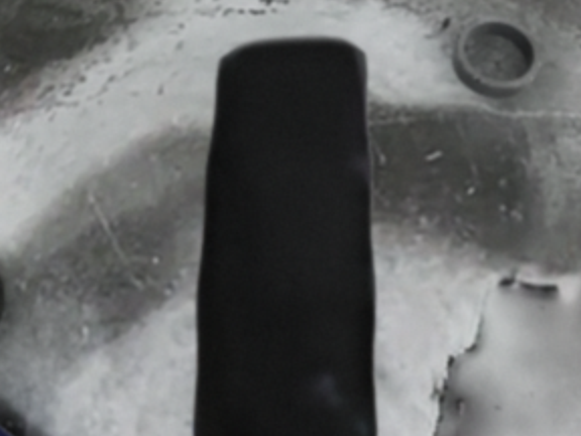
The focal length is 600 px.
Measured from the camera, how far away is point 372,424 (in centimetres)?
6.1

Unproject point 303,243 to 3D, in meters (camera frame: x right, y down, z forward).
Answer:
(0.001, 0.003, 0.067)

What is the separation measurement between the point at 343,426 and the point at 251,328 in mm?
15

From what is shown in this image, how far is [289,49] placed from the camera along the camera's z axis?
76 mm

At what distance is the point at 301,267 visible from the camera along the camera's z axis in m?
0.066

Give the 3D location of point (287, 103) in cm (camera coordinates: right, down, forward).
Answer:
(0.0, -1.4, 7.4)

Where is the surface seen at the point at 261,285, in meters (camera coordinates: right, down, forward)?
(-0.003, 0.008, 0.066)

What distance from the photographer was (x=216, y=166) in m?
0.073

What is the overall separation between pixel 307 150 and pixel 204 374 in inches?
1.13

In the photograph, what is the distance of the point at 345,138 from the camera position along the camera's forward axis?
7.1 cm

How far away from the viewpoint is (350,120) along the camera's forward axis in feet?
0.238

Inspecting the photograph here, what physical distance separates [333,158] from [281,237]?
0.45 inches

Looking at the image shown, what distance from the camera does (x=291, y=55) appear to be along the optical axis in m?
0.076

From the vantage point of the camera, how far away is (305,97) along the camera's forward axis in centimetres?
7.4

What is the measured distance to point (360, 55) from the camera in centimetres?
7.6
